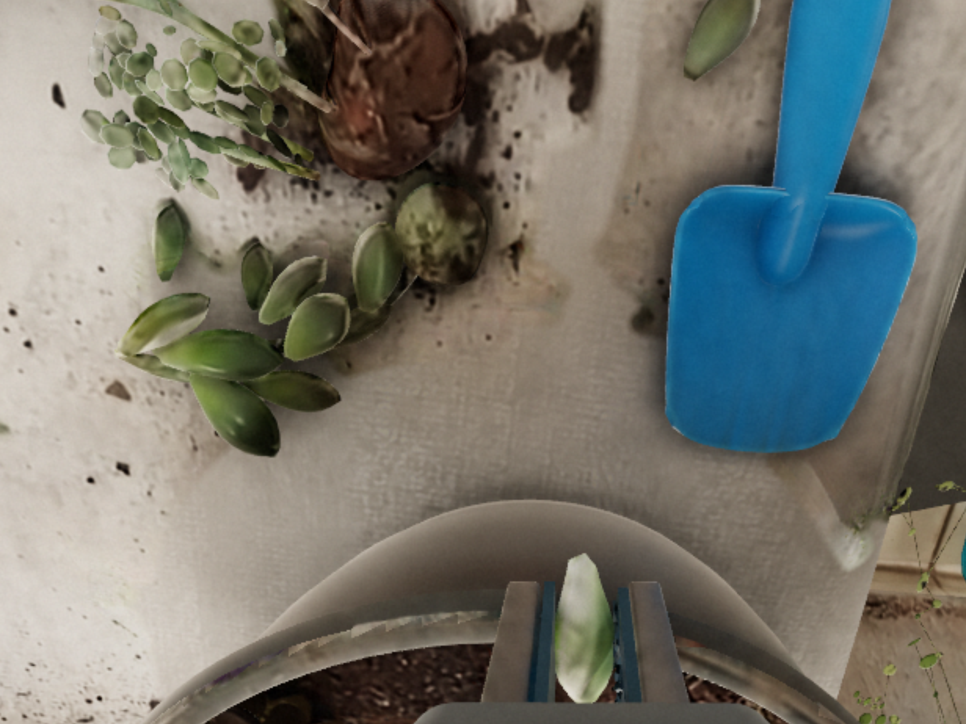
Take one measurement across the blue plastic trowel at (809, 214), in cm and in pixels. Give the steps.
Real size ≈ 6.7 cm
Edge pixels: (690, 205), (912, 222)
Size in the image = √((912 - 690)² + (222 - 205)²) = 223 px
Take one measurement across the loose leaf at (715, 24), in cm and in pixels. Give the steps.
Real size ≈ 1.4 cm
Edge pixels: (699, 15), (743, 40)
Size in the image = √((743 - 699)² + (40 - 15)²) = 51 px
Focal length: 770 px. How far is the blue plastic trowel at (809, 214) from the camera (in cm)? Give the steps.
Distance from the camera = focal length × real size / size in the image = 770 × 6.7 / 223 = 23.1 cm
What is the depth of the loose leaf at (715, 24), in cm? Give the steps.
Distance from the camera = focal length × real size / size in the image = 770 × 1.4 / 51 = 21.1 cm
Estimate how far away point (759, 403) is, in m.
0.272
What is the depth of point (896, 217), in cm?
23.4
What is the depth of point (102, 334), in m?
0.270
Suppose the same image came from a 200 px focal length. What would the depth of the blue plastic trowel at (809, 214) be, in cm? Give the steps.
Distance from the camera = focal length × real size / size in the image = 200 × 6.7 / 223 = 6.0 cm
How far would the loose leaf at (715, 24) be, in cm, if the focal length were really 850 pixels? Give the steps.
Distance from the camera = focal length × real size / size in the image = 850 × 1.4 / 51 = 23.3 cm
